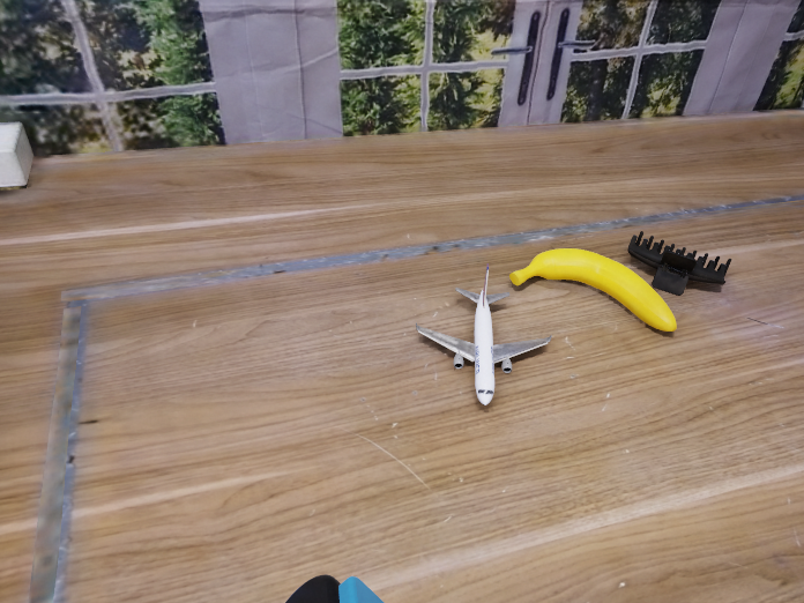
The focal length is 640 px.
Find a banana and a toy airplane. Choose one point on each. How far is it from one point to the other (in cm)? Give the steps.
Banana: at (592, 268), depth: about 67.8 cm
Toy airplane: at (483, 354), depth: about 57.0 cm
Difference in the image plane: about 14.8 cm
Depth difference = 67.8 - 57.0 = 10.8 cm
Total distance = sqrt(difference in the image plane^2 + depth difference^2) = sqrt(14.8^2 + 10.8^2) = 18.3 cm
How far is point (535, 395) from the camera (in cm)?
57.3
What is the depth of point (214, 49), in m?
0.753
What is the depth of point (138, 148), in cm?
80.9
